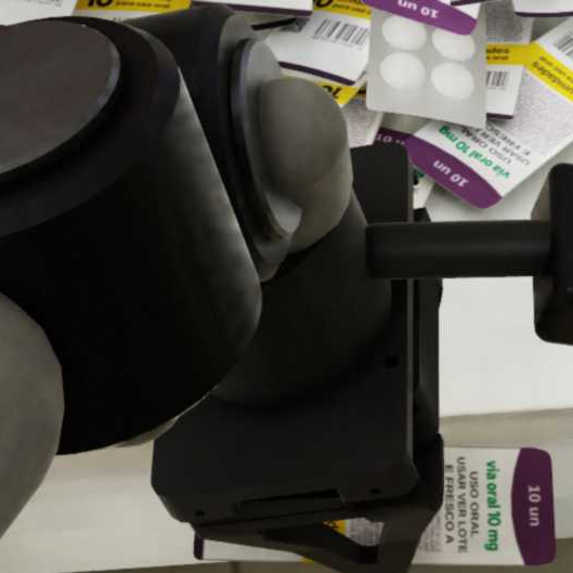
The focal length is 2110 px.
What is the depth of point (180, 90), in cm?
36.5
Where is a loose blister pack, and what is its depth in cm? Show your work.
Position in the image: (413, 76)
Edges: (368, 65), (486, 65)
Span in pixels = 486 - 368 = 118 px
Actual span ≈ 4.2 cm
Depth = focal length · actual span / span in pixels = 2110 · 4.2 / 118 = 75.1 cm
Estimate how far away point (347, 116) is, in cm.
73.6
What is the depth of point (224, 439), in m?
0.520
